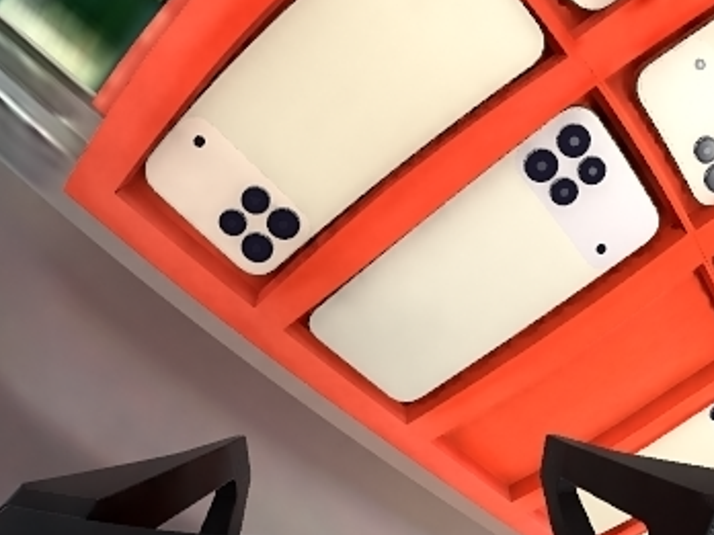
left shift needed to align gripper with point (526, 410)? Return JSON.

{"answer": false}

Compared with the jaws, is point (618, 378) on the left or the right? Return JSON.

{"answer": "right"}

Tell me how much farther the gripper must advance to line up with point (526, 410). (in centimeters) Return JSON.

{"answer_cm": 14.2}

